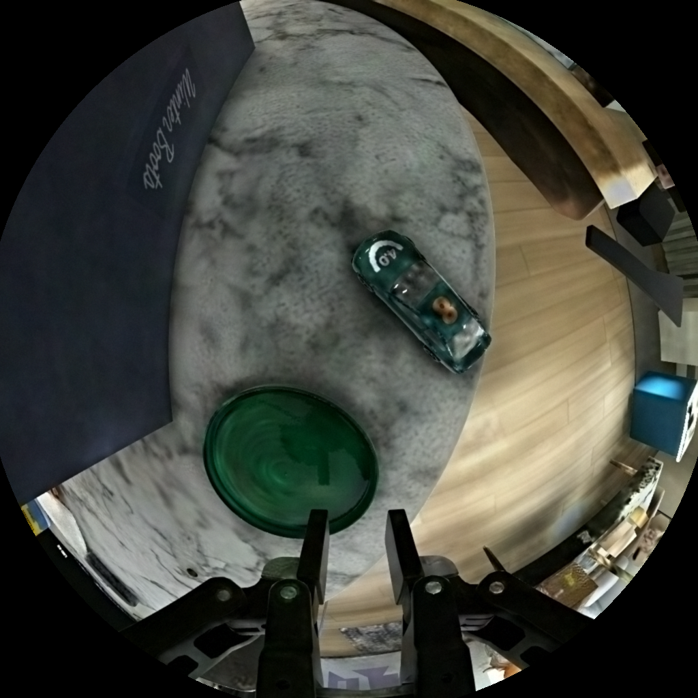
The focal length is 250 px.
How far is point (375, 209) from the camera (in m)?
0.107
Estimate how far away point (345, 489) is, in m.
0.113
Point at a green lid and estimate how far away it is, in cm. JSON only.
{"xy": [251, 470], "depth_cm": 11.1}
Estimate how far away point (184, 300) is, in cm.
10.9
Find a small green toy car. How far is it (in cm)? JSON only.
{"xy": [377, 268], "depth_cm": 9.6}
